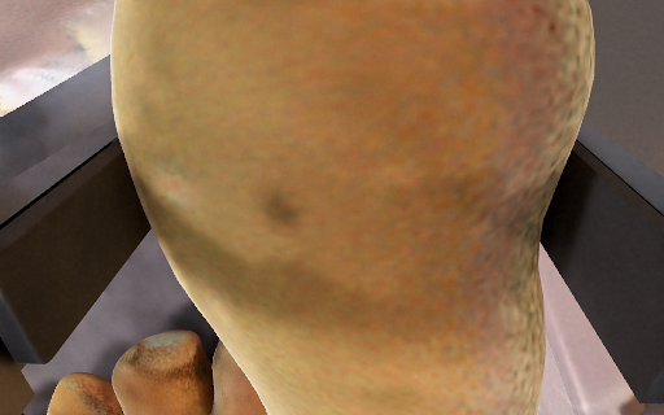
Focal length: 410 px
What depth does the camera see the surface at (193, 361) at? About 21.9 cm.
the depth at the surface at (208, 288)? Looks like 5.6 cm.
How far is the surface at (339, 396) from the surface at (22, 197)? It comes to 4.5 cm.
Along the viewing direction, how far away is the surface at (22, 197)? Its depth is about 4.6 cm.
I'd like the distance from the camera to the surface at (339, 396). Approximately 5.5 cm.
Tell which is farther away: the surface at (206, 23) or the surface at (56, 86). The surface at (56, 86) sits farther back.
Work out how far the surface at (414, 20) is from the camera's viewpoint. Estimated at 3.9 cm.
